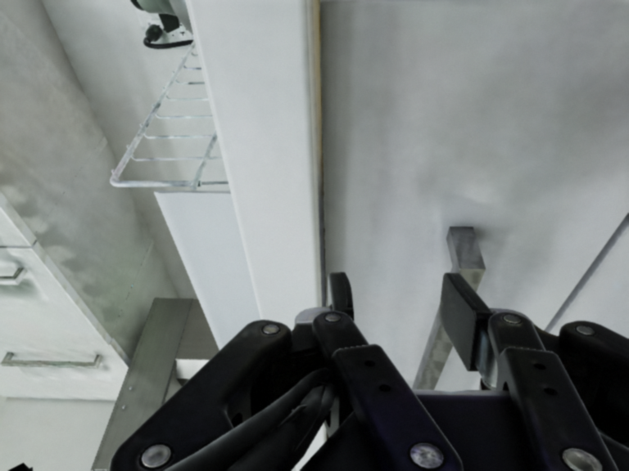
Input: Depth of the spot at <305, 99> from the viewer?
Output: 14.9 cm
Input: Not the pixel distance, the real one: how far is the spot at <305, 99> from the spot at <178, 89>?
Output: 77.6 cm
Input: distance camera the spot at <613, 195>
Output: 20.3 cm
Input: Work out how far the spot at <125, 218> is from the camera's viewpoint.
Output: 101.7 cm
